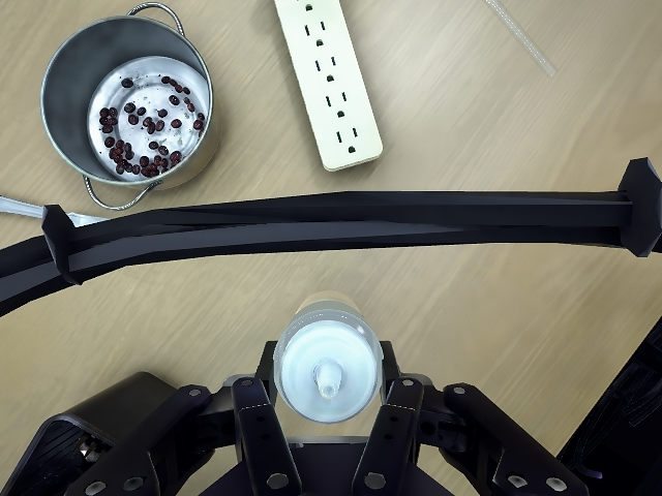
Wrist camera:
Q: What is the direct line distance between point column 533, row 67 and the silver metal pot at column 152, row 53 (centimetres)? Use a full sentence.
A: Measured point to point, point column 533, row 67 and the silver metal pot at column 152, row 53 are 31.4 centimetres apart.
Q: From where this photo was taken, how far away is the silver metal pot at column 152, row 53 (centimetres)? Use a full sentence.
A: From where the picture was taken, the silver metal pot at column 152, row 53 is about 35.9 centimetres away.
Q: camera to the clear straw at column 497, row 5 distance pls
(in centimetres) Use a full sentence.
A: The camera's distance to the clear straw at column 497, row 5 comes out to 36.4 centimetres.
Q: Work out how far the white power strip at column 341, row 133 is from the camera's viewpoint. (in centimetres) Use a full sentence.
A: Seen from the camera, the white power strip at column 341, row 133 lies at a depth of 34.3 centimetres.
Q: depth from camera for point column 329, row 199
(in centimetres) Use a full sentence.
A: The distance between the lens and point column 329, row 199 is 6.0 centimetres.
Q: Please tell me the depth of point column 199, row 267 as seen from the camera. (in centimetres) Use a full sentence.
A: Point column 199, row 267 is at a depth of 36.4 centimetres.
Q: Camera-wise, point column 110, row 269 or point column 247, row 314, which is closer? Use a full sentence.
A: Weighing point column 110, row 269 against point column 247, row 314 for camera distance, the nearer is point column 110, row 269.
